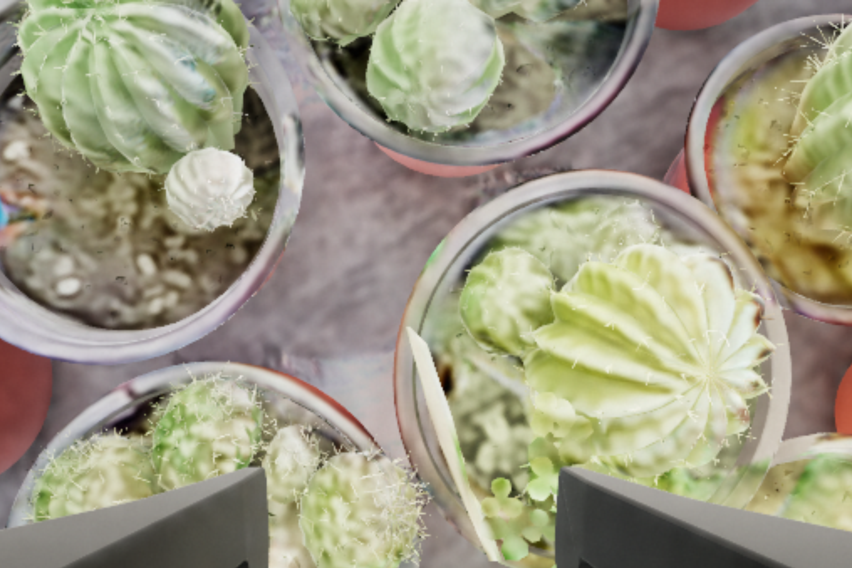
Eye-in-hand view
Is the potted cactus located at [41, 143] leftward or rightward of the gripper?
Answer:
left
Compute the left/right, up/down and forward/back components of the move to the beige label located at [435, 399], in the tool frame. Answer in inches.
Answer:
0.3 in to the right; 0.9 in down; 3.8 in forward
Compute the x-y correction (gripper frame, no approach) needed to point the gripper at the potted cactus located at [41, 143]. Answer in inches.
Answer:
4.6 in to the left; 1.4 in up
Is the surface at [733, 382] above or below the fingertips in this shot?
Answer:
above
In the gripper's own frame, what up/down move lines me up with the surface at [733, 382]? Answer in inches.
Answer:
0.5 in down
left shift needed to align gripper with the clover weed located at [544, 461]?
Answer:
no
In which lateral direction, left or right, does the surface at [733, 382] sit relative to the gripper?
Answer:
right
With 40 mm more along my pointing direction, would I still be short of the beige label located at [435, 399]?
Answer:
yes
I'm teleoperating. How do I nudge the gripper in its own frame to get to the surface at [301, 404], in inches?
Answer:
1.2 in to the left; 1.4 in down; 4.8 in forward
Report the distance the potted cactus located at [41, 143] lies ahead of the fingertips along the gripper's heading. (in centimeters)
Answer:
about 16.5 cm
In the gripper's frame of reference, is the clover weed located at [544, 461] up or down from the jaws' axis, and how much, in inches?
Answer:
1.1 in down
